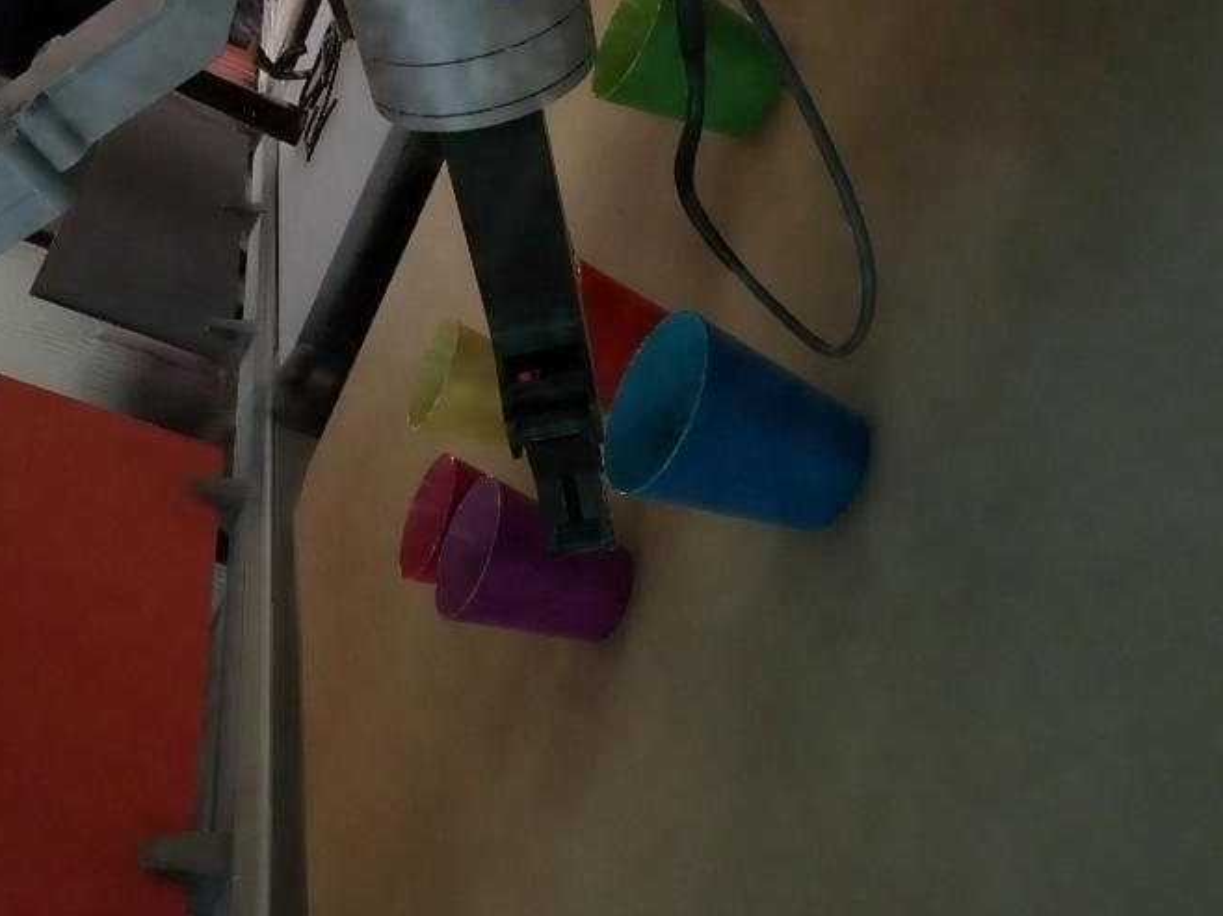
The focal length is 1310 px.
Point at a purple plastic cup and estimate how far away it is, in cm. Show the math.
Location: (573, 591)
Endpoints: (446, 537), (618, 623)
Apparent span = sqrt((618 - 446)^2 + (623 - 537)^2) = 192 px
Actual span: about 10.1 cm
Distance from the camera = focal length * actual span / apparent span = 1310 * 10.1 / 192 = 68.9 cm
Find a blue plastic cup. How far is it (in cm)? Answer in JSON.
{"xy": [725, 392], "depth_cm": 46.8}
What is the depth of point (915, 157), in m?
0.54
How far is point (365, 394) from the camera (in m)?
1.38
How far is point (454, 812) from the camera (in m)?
0.77
